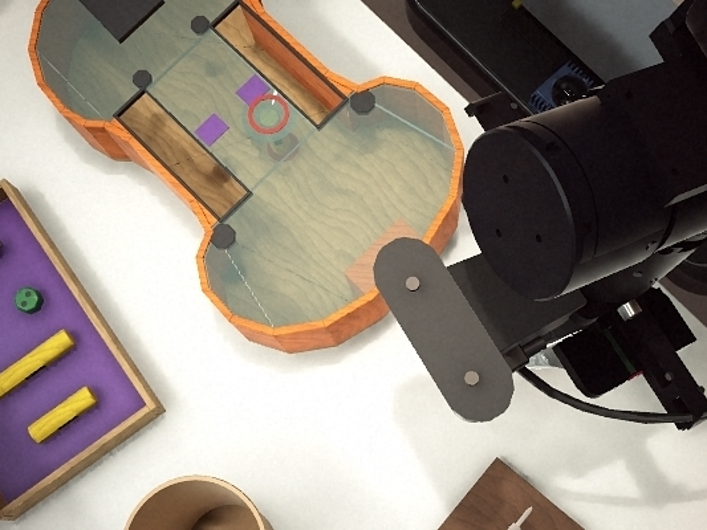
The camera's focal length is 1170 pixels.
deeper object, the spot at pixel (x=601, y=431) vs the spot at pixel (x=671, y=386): the spot at pixel (x=601, y=431)
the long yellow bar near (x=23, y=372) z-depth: 65.4 cm
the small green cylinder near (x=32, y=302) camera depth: 66.5 cm
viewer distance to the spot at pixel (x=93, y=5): 64.7 cm
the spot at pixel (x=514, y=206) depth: 40.1 cm
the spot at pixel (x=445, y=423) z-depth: 64.3 cm
